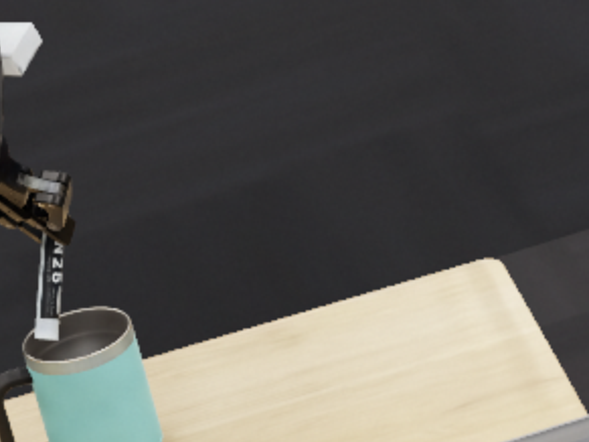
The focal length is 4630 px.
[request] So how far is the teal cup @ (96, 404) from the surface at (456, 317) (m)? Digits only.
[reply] 0.33
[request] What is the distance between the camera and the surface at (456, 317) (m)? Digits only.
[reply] 3.81
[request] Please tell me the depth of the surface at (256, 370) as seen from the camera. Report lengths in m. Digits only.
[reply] 3.81
